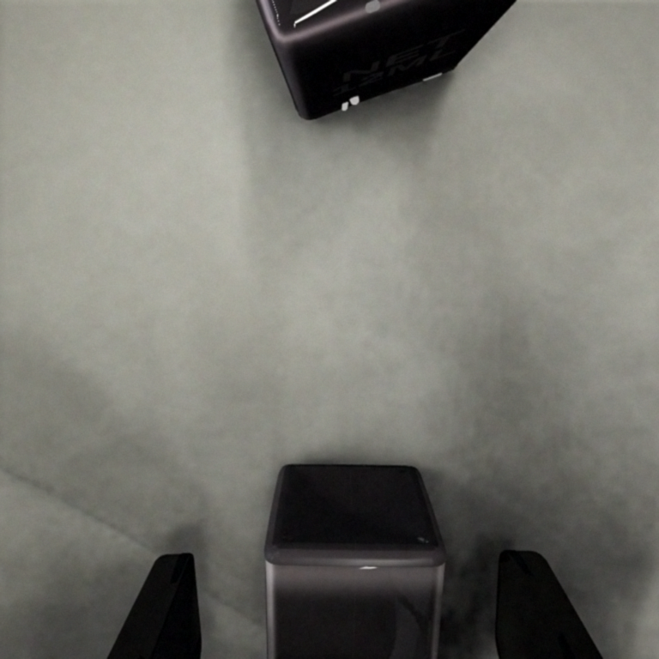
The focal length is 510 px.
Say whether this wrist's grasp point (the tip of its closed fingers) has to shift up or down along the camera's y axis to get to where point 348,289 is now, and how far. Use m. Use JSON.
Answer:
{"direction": "up", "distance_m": 0.056}

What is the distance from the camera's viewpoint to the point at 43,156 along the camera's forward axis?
0.287 feet

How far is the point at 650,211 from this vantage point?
3.42 inches

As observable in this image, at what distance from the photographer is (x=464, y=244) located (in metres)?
0.087

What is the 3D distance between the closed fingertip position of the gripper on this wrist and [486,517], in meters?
0.030

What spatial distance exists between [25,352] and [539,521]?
102 millimetres

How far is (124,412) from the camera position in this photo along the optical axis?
0.099 meters

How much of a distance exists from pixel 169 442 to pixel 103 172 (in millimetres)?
52

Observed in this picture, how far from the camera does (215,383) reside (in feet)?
0.321

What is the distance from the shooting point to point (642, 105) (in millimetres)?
83

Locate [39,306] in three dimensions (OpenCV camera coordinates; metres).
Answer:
(-0.053, -0.004, 0.093)

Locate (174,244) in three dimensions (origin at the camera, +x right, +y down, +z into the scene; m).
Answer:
(-0.027, -0.015, 0.091)

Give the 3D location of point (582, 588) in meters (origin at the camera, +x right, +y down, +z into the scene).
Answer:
(0.052, 0.053, 0.105)

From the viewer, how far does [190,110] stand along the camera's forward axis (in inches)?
3.42

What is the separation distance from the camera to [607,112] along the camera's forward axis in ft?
0.273

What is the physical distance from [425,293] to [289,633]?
0.057 metres

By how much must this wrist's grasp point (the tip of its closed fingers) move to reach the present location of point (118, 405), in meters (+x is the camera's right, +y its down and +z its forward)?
(-0.044, -0.034, 0.003)

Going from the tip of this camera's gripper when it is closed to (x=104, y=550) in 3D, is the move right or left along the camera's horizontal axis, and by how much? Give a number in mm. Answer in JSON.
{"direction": "left", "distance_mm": 51}

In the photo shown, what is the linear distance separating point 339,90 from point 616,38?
49mm

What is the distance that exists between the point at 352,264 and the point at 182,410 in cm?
4.4

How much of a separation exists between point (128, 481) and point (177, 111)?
2.73 inches

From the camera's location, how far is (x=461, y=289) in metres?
0.088
